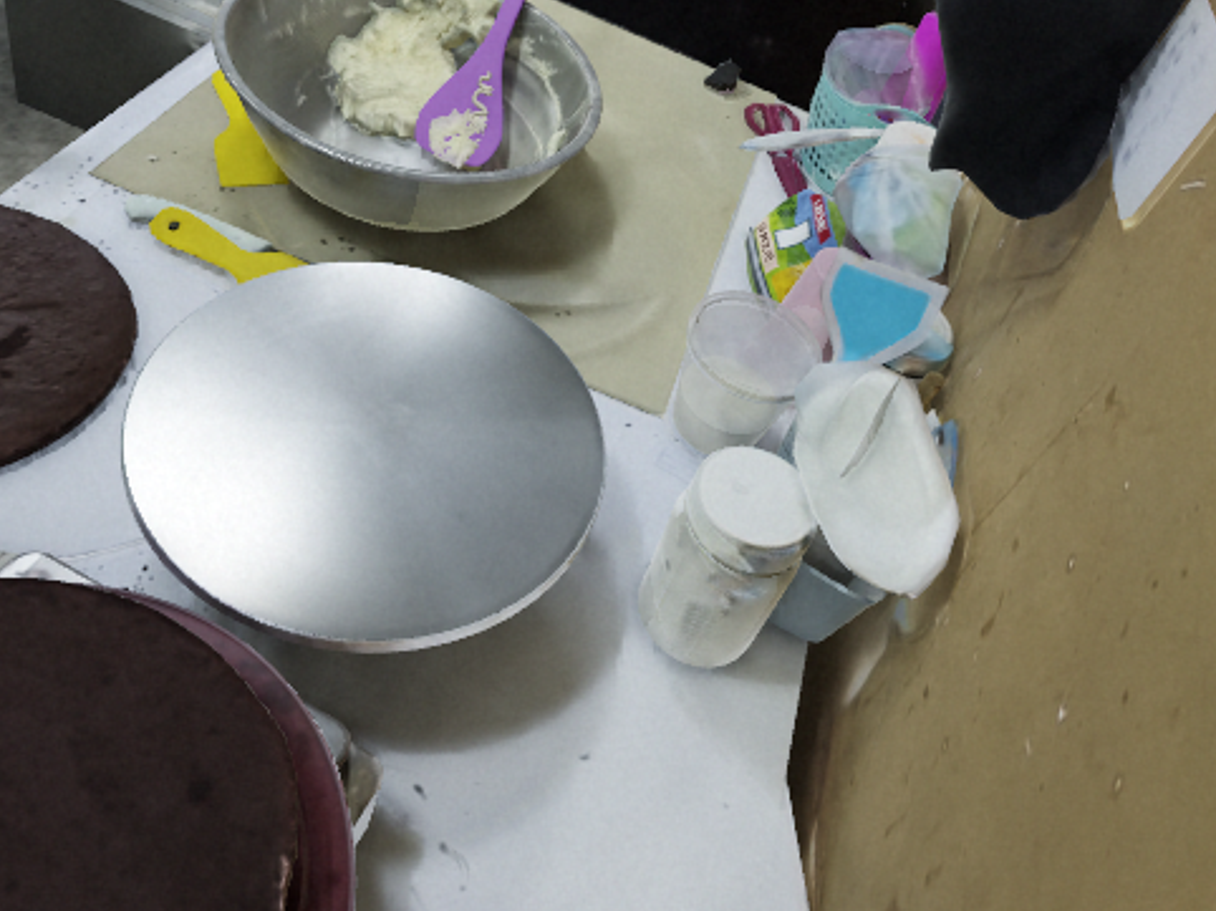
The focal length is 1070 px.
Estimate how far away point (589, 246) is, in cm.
106.4
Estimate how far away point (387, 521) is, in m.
0.65
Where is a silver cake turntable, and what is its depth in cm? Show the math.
Position in the image: (452, 508)
Edges: (121, 458), (605, 458)
Apparent size = 605 - 121 = 484 px
Actual size: about 29.7 cm
Distance = focal length * actual size / apparent size = 1070 * 29.7 / 484 = 65.7 cm
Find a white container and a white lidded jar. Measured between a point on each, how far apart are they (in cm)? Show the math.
White container: at (881, 442), depth: about 73.6 cm
White lidded jar: at (687, 604), depth: about 72.6 cm
Offset in the image plane: about 17.3 cm
Depth offset = 73.6 - 72.6 = 1.0 cm
Total distance = sqrt(offset in the image plane^2 + depth offset^2) = sqrt(17.3^2 + 1.0^2) = 17.3 cm
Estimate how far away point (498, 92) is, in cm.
107.2
